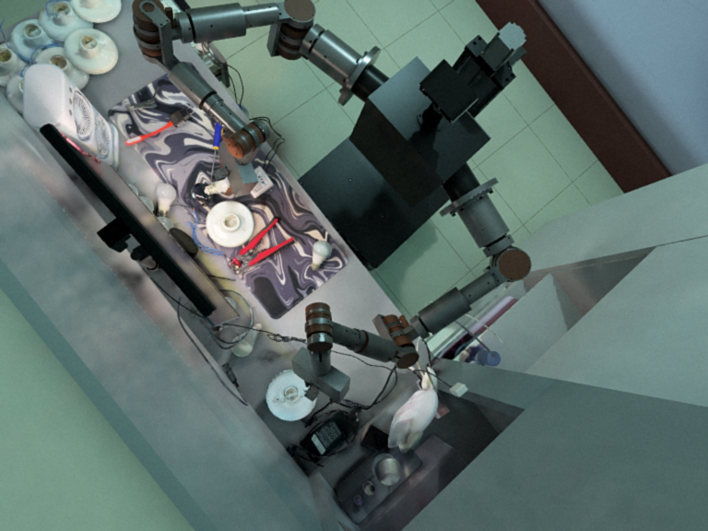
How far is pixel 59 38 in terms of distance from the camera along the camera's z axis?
4.608ft

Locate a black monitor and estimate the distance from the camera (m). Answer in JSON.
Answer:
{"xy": [129, 216], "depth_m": 0.961}

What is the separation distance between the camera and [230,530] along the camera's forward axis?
0.552 metres

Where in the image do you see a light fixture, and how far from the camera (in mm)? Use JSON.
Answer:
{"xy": [22, 45], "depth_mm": 1383}

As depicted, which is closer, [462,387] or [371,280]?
[462,387]

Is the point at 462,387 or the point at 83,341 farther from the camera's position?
the point at 462,387

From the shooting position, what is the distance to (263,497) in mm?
789

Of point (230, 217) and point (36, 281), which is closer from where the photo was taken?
point (36, 281)

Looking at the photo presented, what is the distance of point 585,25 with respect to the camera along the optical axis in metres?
2.157

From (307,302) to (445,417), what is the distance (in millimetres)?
548

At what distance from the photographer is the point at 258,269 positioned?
1449 millimetres

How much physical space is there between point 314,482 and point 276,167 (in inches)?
36.67

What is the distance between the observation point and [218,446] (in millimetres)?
766

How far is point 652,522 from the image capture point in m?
0.516

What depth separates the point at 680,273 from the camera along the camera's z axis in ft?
3.347

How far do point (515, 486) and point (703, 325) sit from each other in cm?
42.6

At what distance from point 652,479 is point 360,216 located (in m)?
1.463

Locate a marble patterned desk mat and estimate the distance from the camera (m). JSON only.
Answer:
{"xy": [292, 265], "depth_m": 1.469}

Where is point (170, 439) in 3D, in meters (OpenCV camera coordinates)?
(-0.225, 0.213, 0.588)

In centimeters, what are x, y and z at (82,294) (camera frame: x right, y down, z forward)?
(-39.0, 4.2, 68.9)

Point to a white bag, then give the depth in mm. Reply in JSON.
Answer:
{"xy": [424, 401], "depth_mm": 1282}

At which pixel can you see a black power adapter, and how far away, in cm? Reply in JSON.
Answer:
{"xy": [320, 446], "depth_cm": 138.3}
